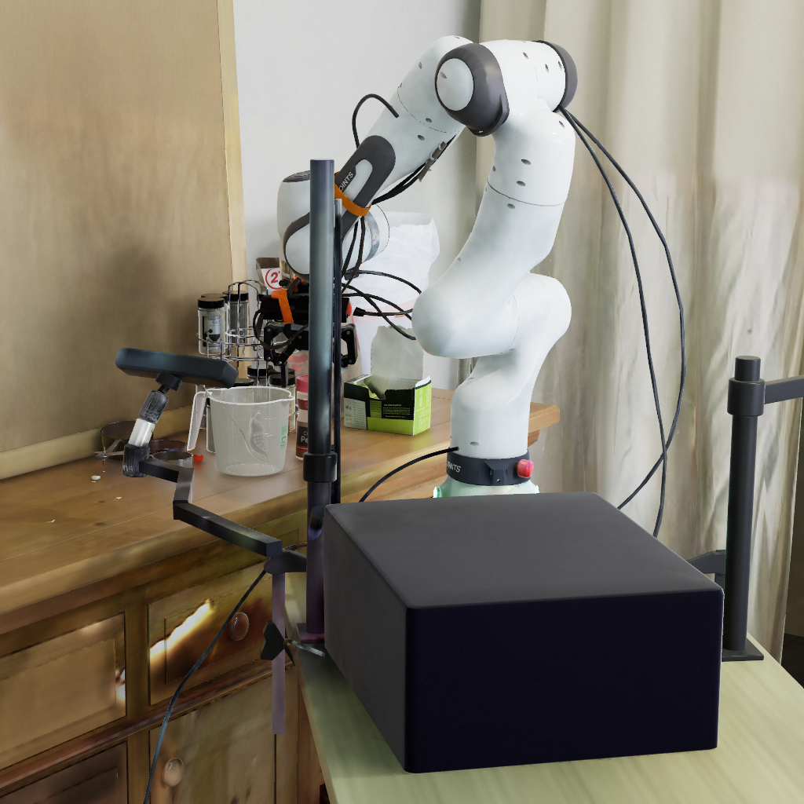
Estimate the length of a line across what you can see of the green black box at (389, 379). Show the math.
Real size ≈ 13.8 cm
Edges: (352, 379), (430, 381)
Size in pixels = sqrt((430 - 352)^2 + (381 - 379)^2) = 78 px
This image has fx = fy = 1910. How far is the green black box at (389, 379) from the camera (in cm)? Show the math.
Distance from the camera = focal length * real size / size in pixels = 1910 * 13.8 / 78 = 337.9 cm
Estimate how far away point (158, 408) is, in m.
2.571
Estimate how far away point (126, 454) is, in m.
2.569
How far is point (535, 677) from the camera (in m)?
2.079
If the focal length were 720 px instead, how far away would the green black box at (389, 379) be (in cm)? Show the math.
Distance from the camera = focal length * real size / size in pixels = 720 * 13.8 / 78 = 127.4 cm
